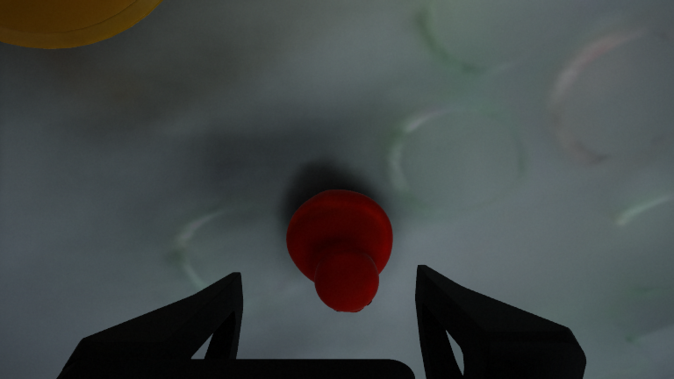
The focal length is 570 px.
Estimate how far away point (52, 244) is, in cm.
27.2
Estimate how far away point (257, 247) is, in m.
0.274
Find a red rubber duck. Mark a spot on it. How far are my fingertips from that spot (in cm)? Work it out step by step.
Where the fingertips would meet: pixel (328, 284), depth ≈ 19.3 cm
Red rubber duck: pixel (354, 253), depth ≈ 24.2 cm
Ahead = object depth - fingertip depth = 24.2 - 19.3 = 4.9 cm
Right of the fingertips ≈ 1.0 cm
Down from the fingertips ≈ -0.5 cm
Straight-line distance = sqrt(ahead^2 + right^2 + down^2) = sqrt(4.9^2 + 1.0^2 + (-0.5)^2) = 5.0 cm
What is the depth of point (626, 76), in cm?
24.0
